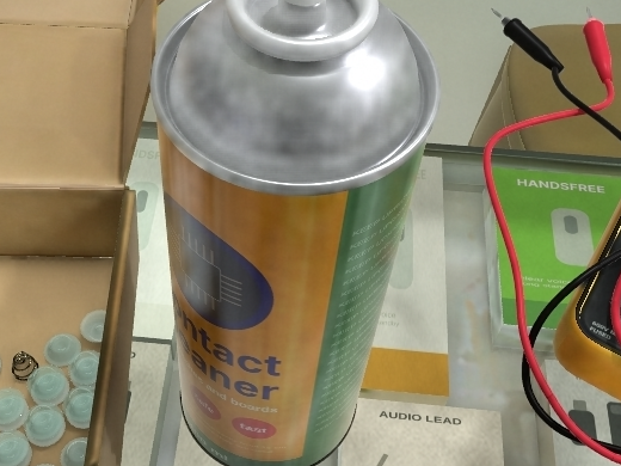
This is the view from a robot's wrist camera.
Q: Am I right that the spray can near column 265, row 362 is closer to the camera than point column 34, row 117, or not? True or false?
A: true
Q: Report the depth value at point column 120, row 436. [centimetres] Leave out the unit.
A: 29.4
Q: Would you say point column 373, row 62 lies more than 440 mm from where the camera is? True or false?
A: false
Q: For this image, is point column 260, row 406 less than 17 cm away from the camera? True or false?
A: false
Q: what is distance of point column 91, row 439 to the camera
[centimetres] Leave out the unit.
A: 26.1
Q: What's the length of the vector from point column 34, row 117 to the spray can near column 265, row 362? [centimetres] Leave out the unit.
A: 16.3
